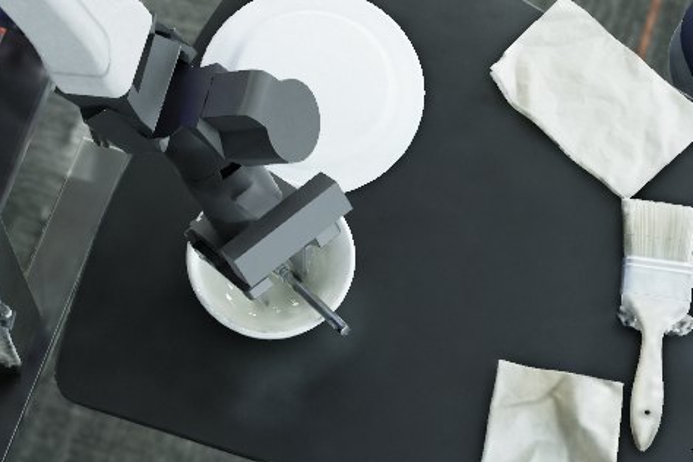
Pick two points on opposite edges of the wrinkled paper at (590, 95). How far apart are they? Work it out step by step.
True size ≈ 16.5 cm
Opposite edges: (521, 35), (668, 162)
Apparent size = √((668 - 521)² + (162 - 35)²) = 194 px
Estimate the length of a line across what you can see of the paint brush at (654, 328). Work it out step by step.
True size ≈ 19.7 cm
Opposite edges: (654, 202), (654, 437)
Apparent size = 437 - 202 = 235 px
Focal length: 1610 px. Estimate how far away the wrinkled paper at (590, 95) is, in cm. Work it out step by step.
Depth = focal length · true size / apparent size = 1610 · 16.5 / 194 = 136.9 cm
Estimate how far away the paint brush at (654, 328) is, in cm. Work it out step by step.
Depth = focal length · true size / apparent size = 1610 · 19.7 / 235 = 135.0 cm
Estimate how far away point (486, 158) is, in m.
1.353
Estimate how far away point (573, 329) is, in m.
1.313
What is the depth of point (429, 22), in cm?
138.7
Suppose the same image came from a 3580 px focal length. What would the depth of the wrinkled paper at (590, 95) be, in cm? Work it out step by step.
Depth = focal length · true size / apparent size = 3580 · 16.5 / 194 = 304.5 cm
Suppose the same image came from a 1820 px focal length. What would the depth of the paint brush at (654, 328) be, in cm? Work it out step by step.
Depth = focal length · true size / apparent size = 1820 · 19.7 / 235 = 152.6 cm
